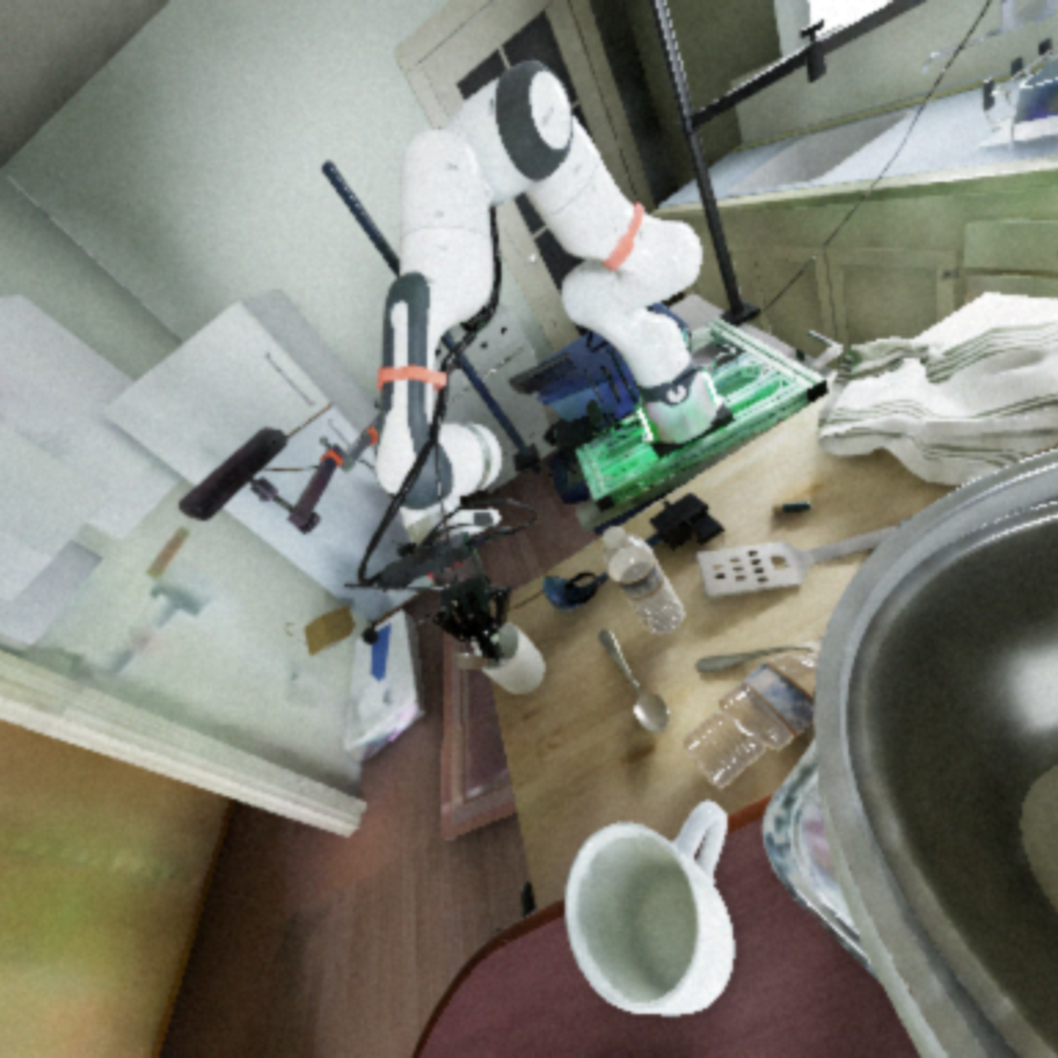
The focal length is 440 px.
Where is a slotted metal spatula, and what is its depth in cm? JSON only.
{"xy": [794, 557], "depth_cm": 61.7}
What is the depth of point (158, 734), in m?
1.38
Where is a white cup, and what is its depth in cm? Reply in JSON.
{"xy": [643, 957], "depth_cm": 30.3}
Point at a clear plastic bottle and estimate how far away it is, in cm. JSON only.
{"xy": [756, 706], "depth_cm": 47.5}
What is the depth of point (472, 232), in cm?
50.1
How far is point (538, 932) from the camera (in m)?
0.35
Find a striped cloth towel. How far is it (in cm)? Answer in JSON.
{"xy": [1045, 362], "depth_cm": 54.7}
